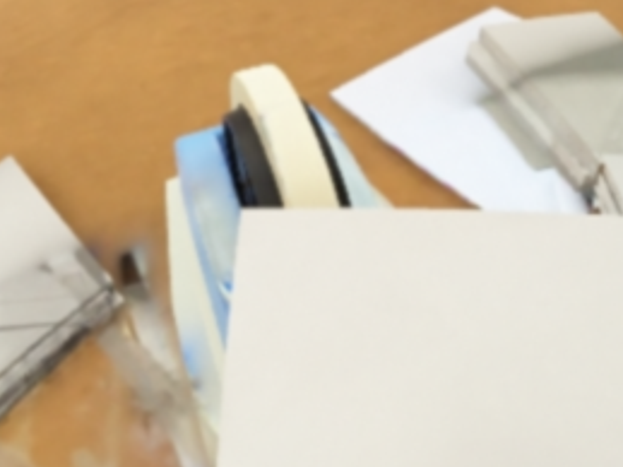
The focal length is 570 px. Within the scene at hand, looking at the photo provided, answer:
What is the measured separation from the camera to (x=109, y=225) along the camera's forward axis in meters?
0.278

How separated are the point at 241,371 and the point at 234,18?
0.352 m

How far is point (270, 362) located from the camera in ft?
0.272

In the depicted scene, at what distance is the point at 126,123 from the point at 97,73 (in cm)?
6.4

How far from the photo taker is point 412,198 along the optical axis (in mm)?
280

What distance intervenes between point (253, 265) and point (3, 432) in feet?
0.622

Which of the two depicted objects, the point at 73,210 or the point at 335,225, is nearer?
the point at 335,225

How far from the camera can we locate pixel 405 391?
79 mm

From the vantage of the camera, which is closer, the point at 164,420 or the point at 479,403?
the point at 479,403

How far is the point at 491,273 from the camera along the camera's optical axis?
9.1 cm

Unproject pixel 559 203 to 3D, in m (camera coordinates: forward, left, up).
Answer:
(0.271, -0.124, 0.017)

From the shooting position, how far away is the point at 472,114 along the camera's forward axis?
0.311 metres

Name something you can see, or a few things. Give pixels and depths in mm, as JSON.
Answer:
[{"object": "grey card sheet", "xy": [27, 282], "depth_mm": 245}]

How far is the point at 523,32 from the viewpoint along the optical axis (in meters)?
0.315

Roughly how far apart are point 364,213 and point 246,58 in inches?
11.08

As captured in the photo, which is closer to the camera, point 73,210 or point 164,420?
point 164,420

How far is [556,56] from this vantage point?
30.1 centimetres

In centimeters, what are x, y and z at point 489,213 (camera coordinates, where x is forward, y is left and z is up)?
(9.9, -3.2, 0.4)
